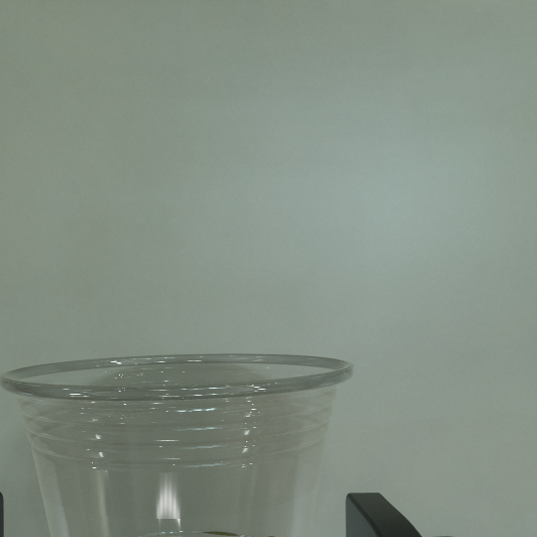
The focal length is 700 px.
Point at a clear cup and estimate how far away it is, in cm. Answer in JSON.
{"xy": [115, 484], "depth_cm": 15.6}
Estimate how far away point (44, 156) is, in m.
0.265
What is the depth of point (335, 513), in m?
0.228
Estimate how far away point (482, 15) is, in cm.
27.7
